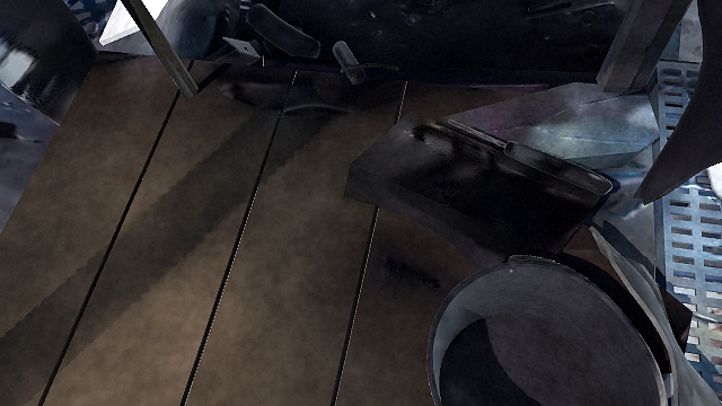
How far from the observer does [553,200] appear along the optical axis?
0.64m

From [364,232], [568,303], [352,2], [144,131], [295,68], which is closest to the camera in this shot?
[568,303]

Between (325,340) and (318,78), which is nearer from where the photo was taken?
(325,340)

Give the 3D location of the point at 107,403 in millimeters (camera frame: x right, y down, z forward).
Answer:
(-311, 246, 672)

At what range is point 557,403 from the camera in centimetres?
61.5

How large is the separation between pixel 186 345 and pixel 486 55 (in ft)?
2.58

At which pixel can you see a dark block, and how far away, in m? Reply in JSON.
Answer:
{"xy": [431, 179], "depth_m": 0.669}

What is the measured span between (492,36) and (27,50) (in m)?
0.86

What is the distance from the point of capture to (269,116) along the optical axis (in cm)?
84.7

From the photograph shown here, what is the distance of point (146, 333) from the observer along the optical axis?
70.8 centimetres

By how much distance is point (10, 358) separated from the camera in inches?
28.01

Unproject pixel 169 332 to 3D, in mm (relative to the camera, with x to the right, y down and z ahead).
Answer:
(-246, 166, 705)

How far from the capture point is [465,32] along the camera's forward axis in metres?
1.13

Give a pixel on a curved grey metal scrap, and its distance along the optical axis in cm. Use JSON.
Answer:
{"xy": [637, 274], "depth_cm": 55.2}

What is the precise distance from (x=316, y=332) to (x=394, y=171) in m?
0.22

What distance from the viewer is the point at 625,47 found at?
67.7cm

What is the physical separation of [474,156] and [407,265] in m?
0.16

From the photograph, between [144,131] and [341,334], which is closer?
[341,334]

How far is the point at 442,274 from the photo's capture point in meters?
0.70
